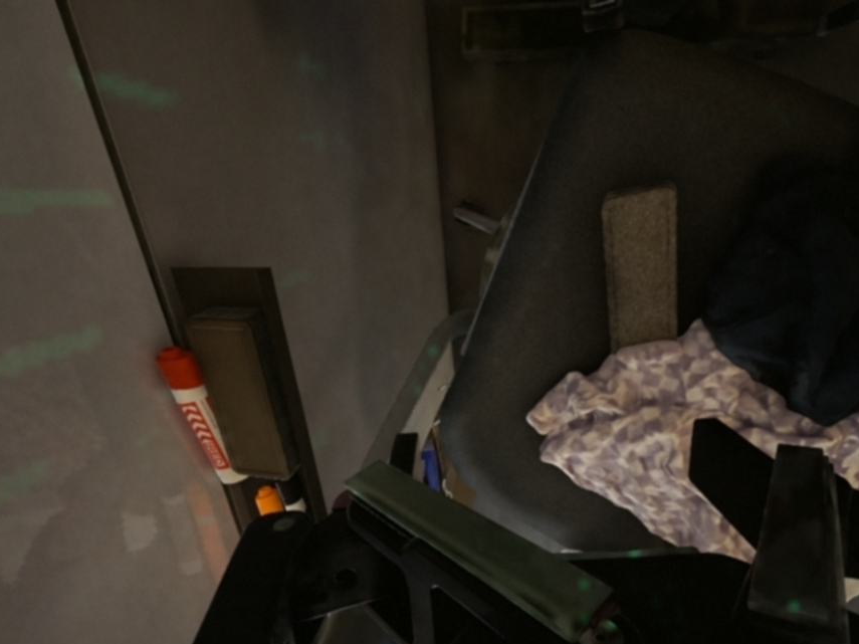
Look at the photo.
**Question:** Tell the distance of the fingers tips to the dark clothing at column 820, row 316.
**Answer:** About 30.5 centimeters.

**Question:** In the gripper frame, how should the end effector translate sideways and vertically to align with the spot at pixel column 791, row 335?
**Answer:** Right by 23.4 centimeters, then down by 1.7 centimeters.

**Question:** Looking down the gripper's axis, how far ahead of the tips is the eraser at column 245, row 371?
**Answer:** About 17.4 centimeters.

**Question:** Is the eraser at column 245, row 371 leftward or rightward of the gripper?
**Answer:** Left.

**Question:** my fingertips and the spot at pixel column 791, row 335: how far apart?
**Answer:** About 32.0 centimeters.

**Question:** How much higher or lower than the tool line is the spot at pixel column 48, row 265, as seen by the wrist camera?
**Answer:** Up by 4.5 centimeters.

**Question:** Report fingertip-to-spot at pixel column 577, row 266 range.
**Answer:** About 29.9 centimeters.

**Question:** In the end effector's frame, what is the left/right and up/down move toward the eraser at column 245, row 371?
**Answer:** Left by 17.0 centimeters, then down by 2.9 centimeters.

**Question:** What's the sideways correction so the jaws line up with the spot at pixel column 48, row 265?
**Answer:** Left by 24.6 centimeters.

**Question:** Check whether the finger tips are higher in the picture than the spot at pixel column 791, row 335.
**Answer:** No.

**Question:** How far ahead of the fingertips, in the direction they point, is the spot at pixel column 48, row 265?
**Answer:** About 12.6 centimeters.

